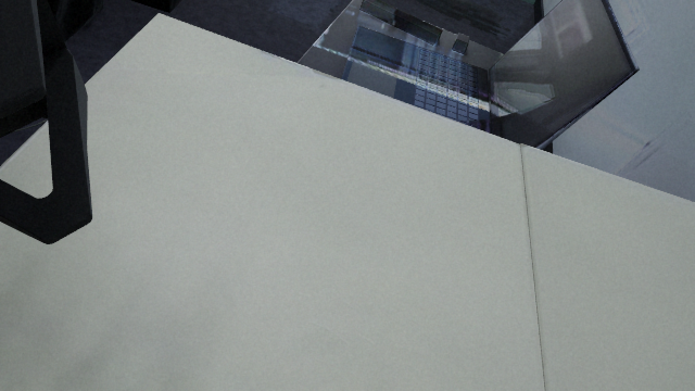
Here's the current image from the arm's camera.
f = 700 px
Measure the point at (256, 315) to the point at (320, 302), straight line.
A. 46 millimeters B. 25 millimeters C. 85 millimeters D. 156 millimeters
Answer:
A
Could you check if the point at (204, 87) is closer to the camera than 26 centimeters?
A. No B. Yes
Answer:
A
